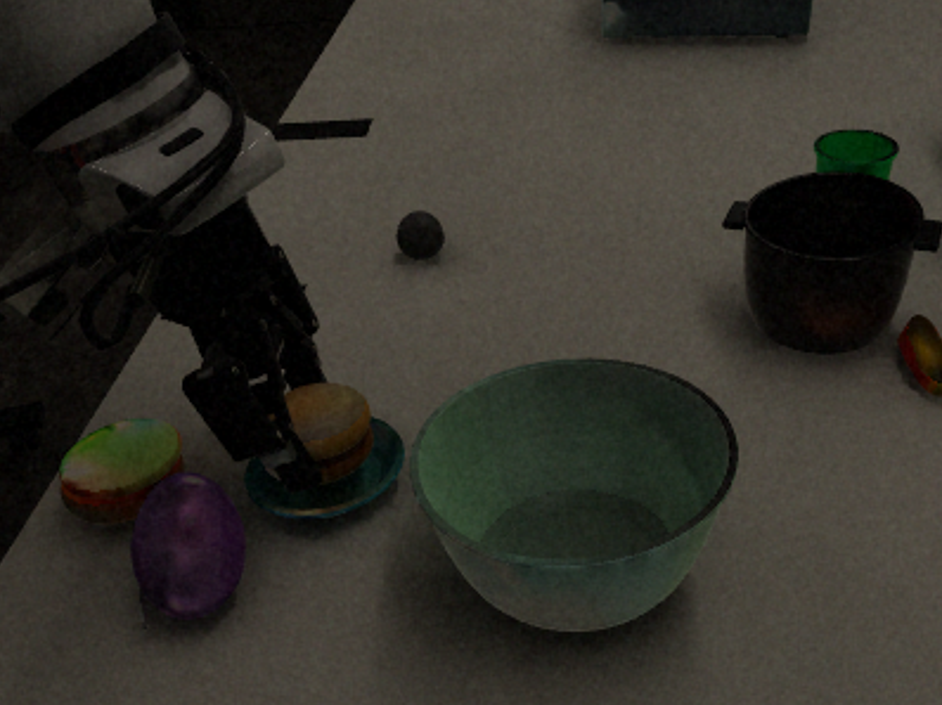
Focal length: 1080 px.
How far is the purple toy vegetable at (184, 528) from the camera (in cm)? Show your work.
True size ≈ 7.7 cm
Opposite edges: (176, 473), (199, 616)
Size in pixels = √((199 − 176)² + (616 − 473)²) = 145 px
Distance = focal length × true size ÷ size in pixels = 1080 × 7.7 ÷ 145 = 57.4 cm
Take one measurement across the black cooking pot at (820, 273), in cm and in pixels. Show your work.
True size ≈ 13.2 cm
Opposite edges: (816, 172), (870, 345)
Size in pixels = √((870 − 816)² + (345 − 172)²) = 181 px
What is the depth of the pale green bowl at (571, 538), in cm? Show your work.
True size ≈ 16.0 cm
Opposite edges: (430, 414), (702, 550)
Size in pixels = √((702 − 430)² + (550 − 414)²) = 304 px
Distance = focal length × true size ÷ size in pixels = 1080 × 16.0 ÷ 304 = 56.8 cm
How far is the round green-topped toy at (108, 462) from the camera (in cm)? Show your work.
True size ≈ 7.5 cm
Opposite edges: (59, 479), (182, 438)
Size in pixels = √((182 − 59)² + (479 − 438)²) = 130 px
Distance = focal length × true size ÷ size in pixels = 1080 × 7.5 ÷ 130 = 62.3 cm
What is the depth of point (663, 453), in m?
0.599
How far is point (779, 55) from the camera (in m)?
1.220
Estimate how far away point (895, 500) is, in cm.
61.4
